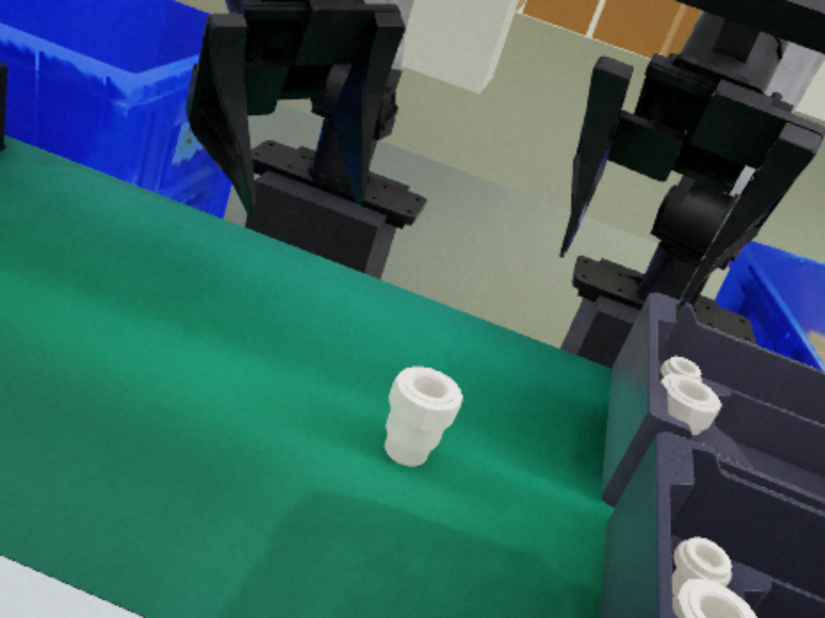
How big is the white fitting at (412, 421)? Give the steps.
Real size ~ 6.5 cm
Edge pixels: (394, 459), (438, 371)
Size in pixels = sqrt((438 - 394)**2 + (459 - 371)**2) = 98 px
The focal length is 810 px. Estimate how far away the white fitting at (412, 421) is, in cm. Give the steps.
Distance = focal length * real size / size in pixels = 810 * 6.5 / 98 = 53.7 cm
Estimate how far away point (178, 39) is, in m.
1.15
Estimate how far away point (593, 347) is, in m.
0.84
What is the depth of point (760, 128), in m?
0.44
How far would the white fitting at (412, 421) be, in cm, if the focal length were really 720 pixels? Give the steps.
Distance = focal length * real size / size in pixels = 720 * 6.5 / 98 = 47.8 cm
